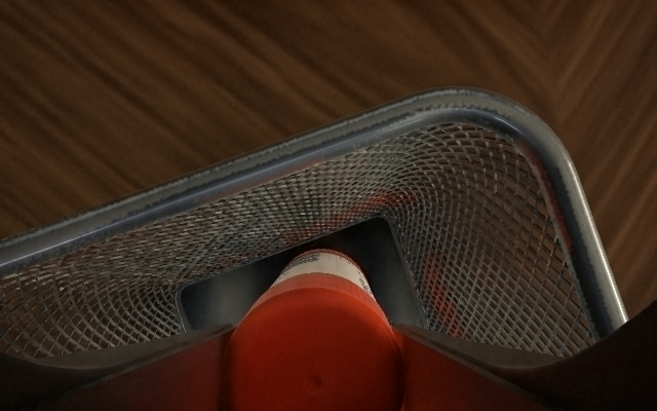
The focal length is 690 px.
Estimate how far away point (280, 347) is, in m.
0.099
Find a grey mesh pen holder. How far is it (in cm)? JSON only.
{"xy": [384, 138], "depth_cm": 9.8}
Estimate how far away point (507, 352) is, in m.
0.069
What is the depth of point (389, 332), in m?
0.099
